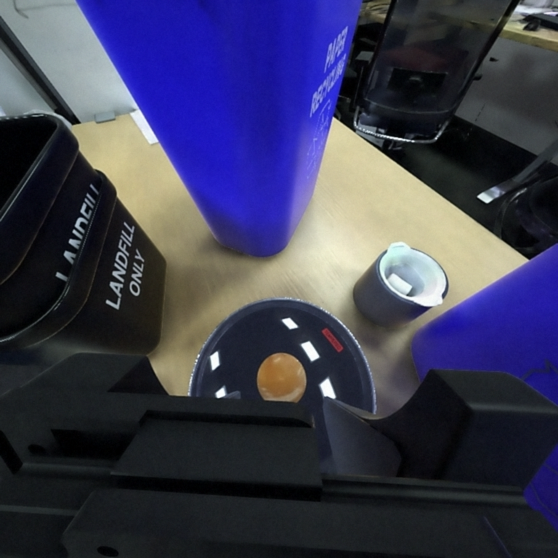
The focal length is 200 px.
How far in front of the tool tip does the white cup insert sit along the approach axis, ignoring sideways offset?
around 15.4 cm

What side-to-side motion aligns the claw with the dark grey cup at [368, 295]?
11.5 cm to the right

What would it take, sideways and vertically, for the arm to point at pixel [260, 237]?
3.7 cm to the left, 9.2 cm up

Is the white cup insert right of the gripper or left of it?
right

